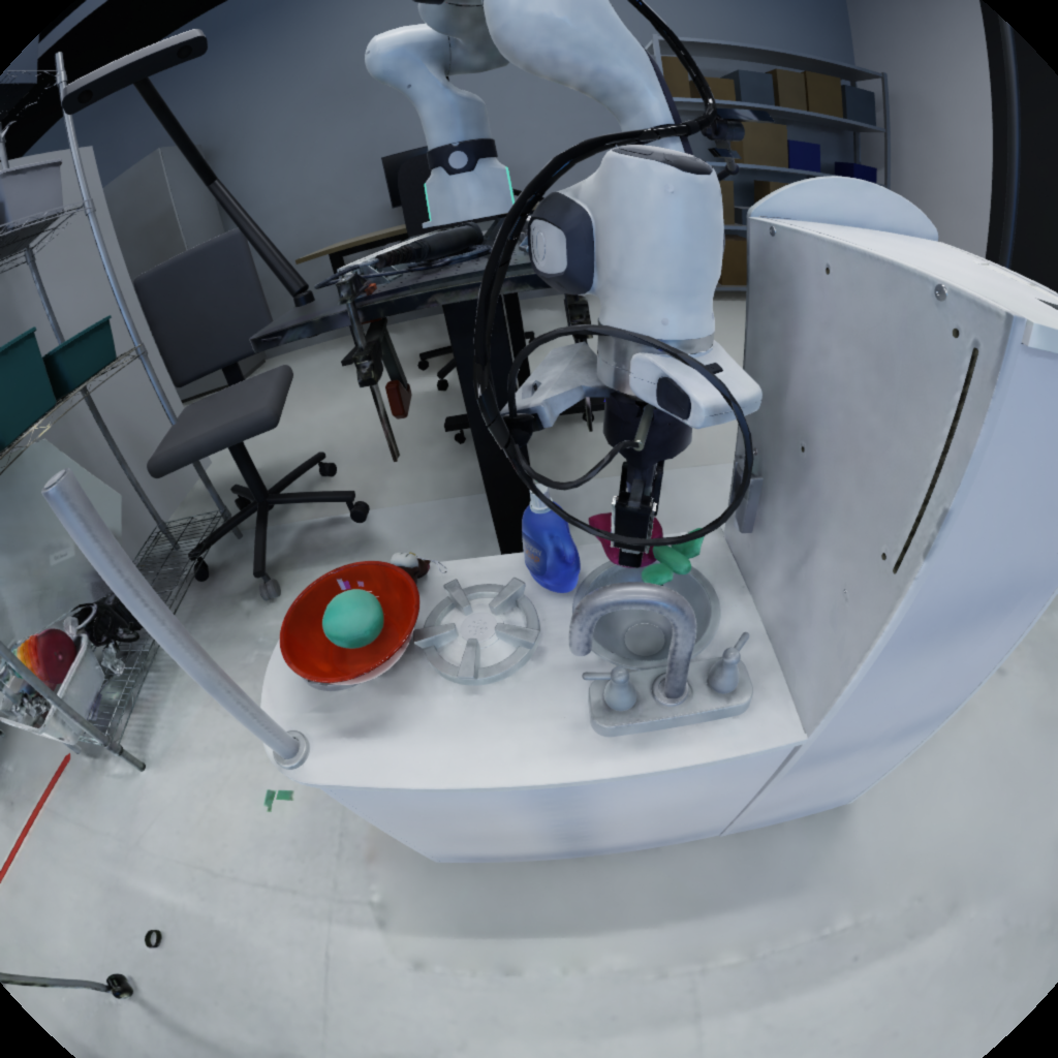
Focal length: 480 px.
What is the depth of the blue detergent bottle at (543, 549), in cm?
54.3
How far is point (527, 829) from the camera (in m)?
0.510
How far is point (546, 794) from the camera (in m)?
0.415
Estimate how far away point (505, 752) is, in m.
0.408
